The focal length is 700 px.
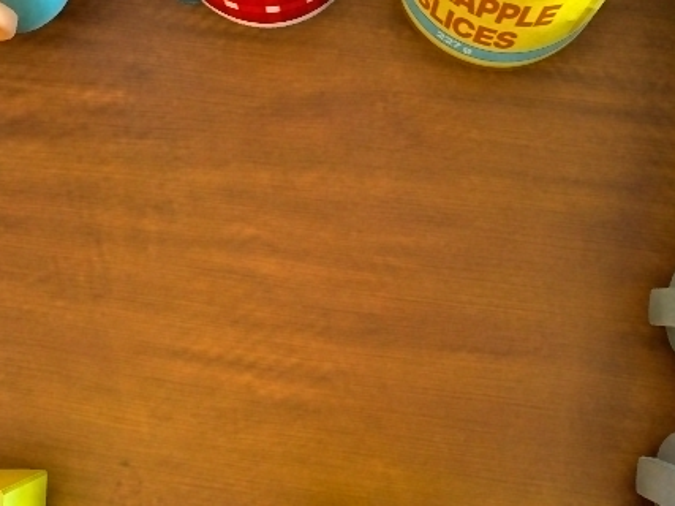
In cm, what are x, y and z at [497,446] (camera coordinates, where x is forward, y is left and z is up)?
(20.9, -4.7, -5.7)

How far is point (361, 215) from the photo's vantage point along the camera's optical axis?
217mm

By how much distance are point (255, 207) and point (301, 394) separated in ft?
0.19

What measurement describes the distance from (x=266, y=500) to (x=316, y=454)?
0.065 feet

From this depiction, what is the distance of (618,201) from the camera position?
0.22 meters

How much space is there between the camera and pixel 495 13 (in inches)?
7.31

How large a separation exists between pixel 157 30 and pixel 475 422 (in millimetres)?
157

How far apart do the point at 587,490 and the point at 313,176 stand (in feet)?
0.41

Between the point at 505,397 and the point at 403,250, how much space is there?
0.05m

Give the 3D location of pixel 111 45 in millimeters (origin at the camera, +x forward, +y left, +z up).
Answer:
(224, 72, 67)

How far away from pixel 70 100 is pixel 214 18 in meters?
0.05

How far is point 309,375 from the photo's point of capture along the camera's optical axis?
21.2cm

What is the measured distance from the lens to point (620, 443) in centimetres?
20.9

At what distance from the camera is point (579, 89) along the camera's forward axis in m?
0.22

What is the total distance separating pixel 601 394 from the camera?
211 millimetres

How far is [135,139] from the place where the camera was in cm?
22.1

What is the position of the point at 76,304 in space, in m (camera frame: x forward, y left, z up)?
(0.215, 0.080, -0.016)

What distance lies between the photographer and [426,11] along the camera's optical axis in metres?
0.21
